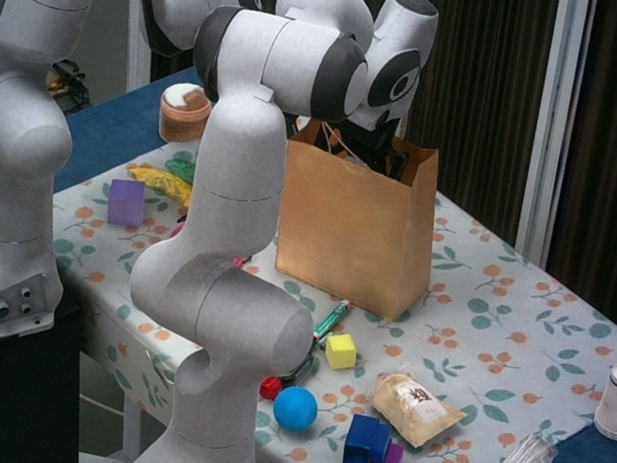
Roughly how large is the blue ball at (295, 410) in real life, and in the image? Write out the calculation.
Actual size ~ 6.2 cm
Edge pixels: (295, 386), (295, 431)
Size in the image = 431 - 386 = 45 px
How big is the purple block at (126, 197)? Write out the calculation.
Actual size ~ 7.0 cm
Edge pixels: (124, 224), (128, 180)
Size in the image = sqrt((128 - 124)**2 + (224 - 180)**2) = 44 px
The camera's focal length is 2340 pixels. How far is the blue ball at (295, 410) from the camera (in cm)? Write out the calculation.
Distance from the camera = focal length * actual size / size in the image = 2340 * 6.2 / 45 = 322.4 cm
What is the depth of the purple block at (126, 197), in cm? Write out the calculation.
Distance from the camera = focal length * actual size / size in the image = 2340 * 7.0 / 44 = 372.3 cm
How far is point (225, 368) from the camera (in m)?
2.94
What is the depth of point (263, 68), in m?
2.82
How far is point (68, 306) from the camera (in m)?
3.45
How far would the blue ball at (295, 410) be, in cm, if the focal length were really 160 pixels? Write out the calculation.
Distance from the camera = focal length * actual size / size in the image = 160 * 6.2 / 45 = 22.0 cm
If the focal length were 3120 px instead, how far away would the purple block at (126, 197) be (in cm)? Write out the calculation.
Distance from the camera = focal length * actual size / size in the image = 3120 * 7.0 / 44 = 496.4 cm
